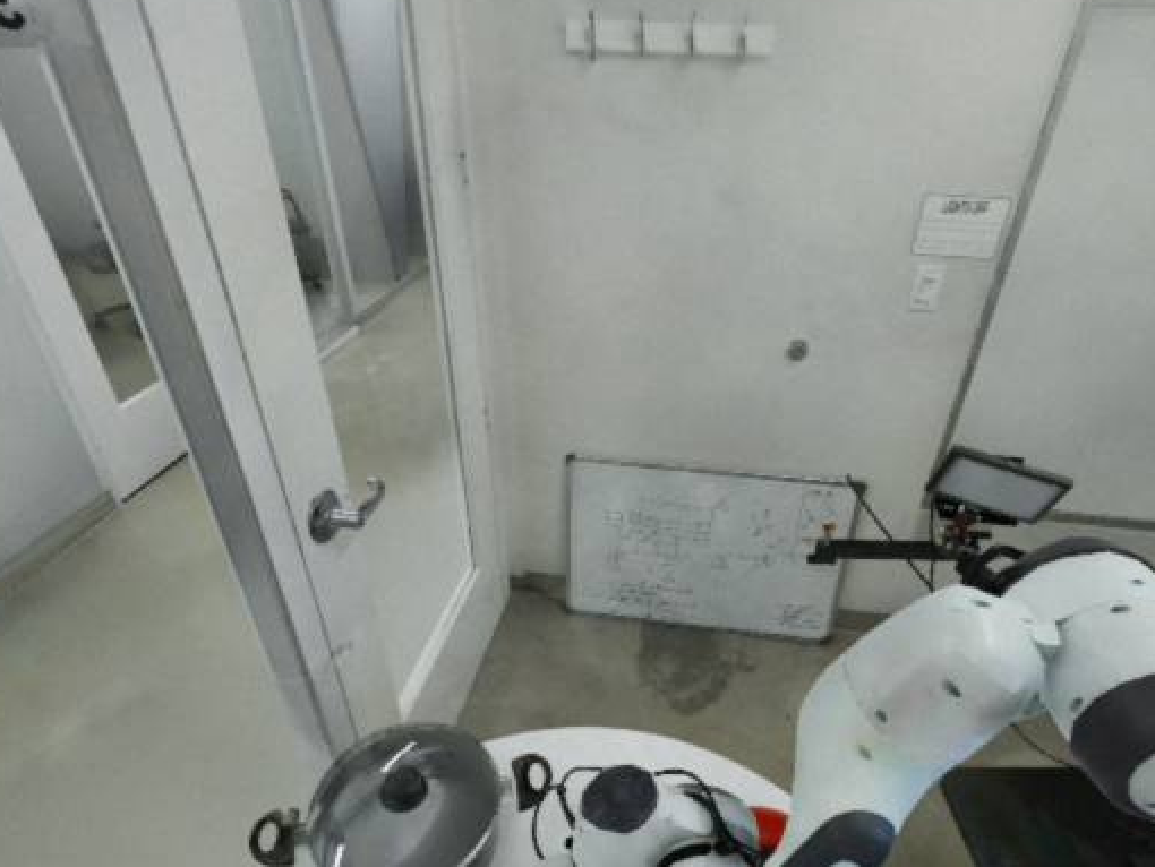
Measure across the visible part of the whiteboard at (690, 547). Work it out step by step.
Physical size ~ 89.8 cm
Endpoints: (566, 535), (848, 564)
Size in the image = sqrt((848 - 566)**2 + (564 - 535)**2) = 283 px
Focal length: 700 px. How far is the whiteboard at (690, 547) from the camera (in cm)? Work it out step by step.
Depth = focal length * physical size / size in the image = 700 * 89.8 / 283 = 222.1 cm
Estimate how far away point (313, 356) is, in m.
1.11
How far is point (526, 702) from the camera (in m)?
2.11
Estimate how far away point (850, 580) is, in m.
2.27
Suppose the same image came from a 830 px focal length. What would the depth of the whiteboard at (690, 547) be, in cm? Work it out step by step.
Depth = focal length * physical size / size in the image = 830 * 89.8 / 283 = 263.4 cm
